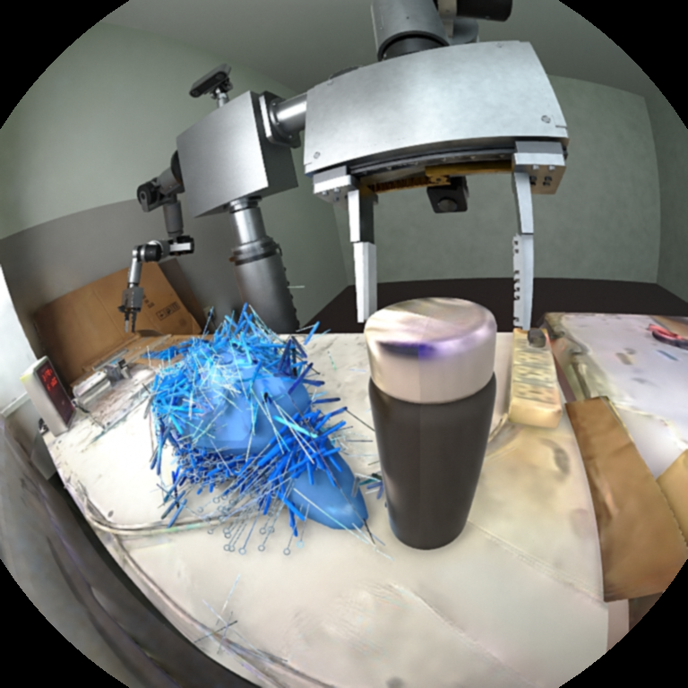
The camera's distance to the spot at pixel (227, 427) comes out to 27 cm.
In camera coordinates, the dark cylindrical container at pixel (436, 458) has a depth of 13 cm.
Comparing the flat brown cardboard at pixel (612, 464) and the spot at pixel (534, 136), the smaller distance from the camera belongs to the spot at pixel (534, 136).
The spot at pixel (472, 482) sits 15 cm from the camera.
The scene depth at the spot at pixel (449, 96) is 9 cm.
